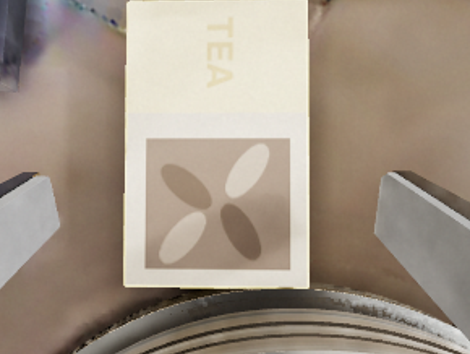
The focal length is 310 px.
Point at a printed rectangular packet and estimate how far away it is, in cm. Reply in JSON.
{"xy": [247, 99], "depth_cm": 9.7}
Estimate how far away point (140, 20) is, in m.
0.099
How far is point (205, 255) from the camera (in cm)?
9.6
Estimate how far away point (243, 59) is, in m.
0.097
